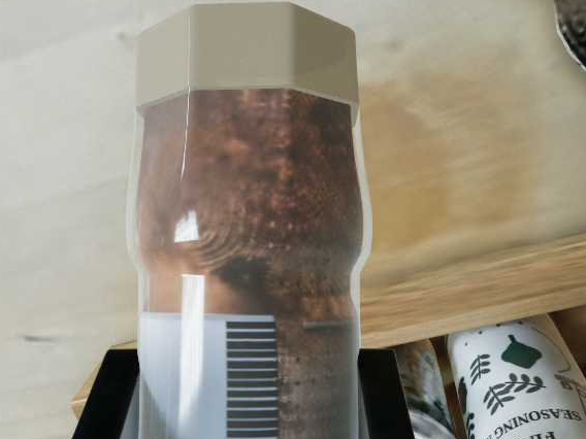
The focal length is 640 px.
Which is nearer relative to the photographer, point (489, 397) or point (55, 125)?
point (489, 397)

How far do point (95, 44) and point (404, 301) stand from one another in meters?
0.179

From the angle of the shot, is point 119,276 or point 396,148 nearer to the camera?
point 396,148

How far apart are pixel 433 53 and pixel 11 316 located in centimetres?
25.3

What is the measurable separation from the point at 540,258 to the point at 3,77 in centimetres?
25.7

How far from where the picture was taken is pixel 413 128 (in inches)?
11.16

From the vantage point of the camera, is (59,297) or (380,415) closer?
(380,415)

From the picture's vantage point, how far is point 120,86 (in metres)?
0.291

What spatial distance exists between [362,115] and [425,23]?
0.152 feet

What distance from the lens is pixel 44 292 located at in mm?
333

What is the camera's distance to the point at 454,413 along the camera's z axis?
30.4cm

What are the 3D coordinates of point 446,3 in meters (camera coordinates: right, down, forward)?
(0.063, -0.089, 0.265)

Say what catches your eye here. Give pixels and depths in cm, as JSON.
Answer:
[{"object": "container", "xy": [284, 265], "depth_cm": 10.0}]

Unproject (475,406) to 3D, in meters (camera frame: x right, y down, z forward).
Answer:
(0.068, 0.070, 0.239)

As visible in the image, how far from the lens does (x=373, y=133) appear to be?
0.286 metres

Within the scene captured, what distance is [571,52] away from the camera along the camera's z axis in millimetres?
257

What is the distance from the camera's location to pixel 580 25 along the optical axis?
0.259 metres

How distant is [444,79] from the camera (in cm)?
27.5
